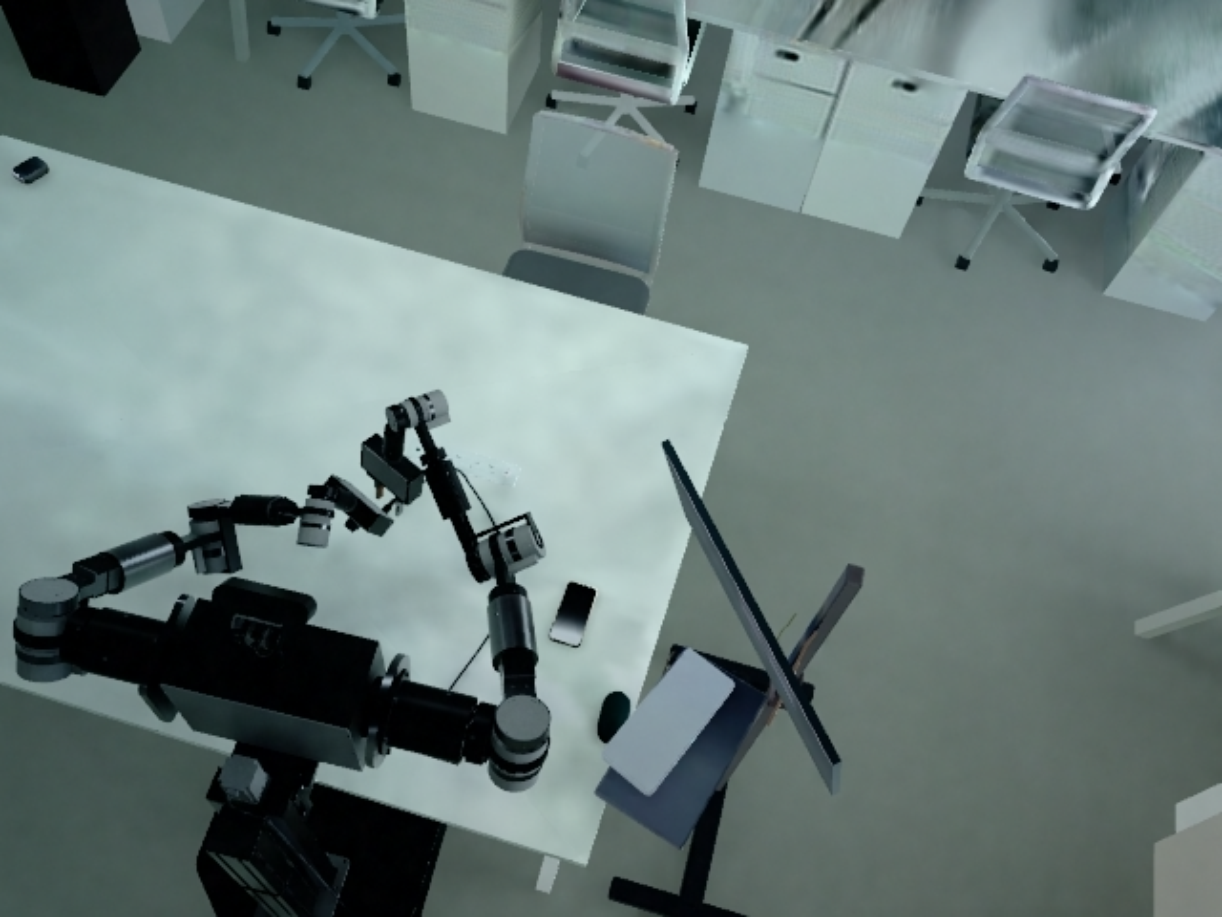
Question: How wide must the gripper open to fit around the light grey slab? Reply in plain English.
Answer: Somewhere near 0.13 metres.

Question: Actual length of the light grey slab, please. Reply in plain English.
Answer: About 0.30 metres, I think.

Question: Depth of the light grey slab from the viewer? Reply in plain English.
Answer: Its depth is about 2.25 metres.

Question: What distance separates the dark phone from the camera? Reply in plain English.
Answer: 2.47 metres from the camera.

